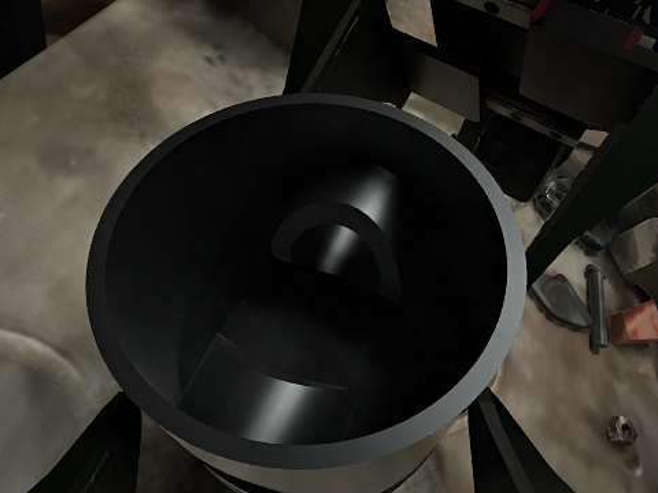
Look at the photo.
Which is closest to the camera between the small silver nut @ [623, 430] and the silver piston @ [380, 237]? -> silver piston
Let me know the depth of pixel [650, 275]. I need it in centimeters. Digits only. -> 34.2
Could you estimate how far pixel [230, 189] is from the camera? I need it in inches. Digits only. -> 6.7
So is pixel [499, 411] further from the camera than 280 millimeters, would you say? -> no
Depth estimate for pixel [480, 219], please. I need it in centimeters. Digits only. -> 13.8
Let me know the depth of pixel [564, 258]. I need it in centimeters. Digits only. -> 34.6
